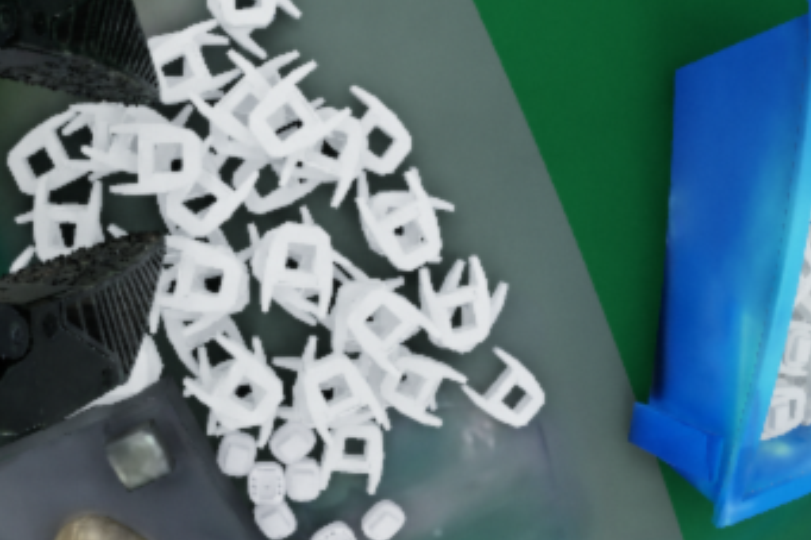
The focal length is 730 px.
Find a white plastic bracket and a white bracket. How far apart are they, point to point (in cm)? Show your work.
White plastic bracket: at (203, 298), depth ≈ 22.6 cm
White bracket: at (151, 136), depth ≈ 22.0 cm
Difference in the image plane ≈ 5.4 cm
Depth difference = 22.6 - 22.0 = 0.6 cm
Straight-line distance = √(difference in the image plane² + depth difference²) = √(5.4² + 0.6²) = 5.4 cm
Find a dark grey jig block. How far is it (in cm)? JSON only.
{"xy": [148, 493], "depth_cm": 23.2}
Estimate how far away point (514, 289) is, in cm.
27.6
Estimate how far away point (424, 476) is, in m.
0.275
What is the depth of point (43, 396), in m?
0.123
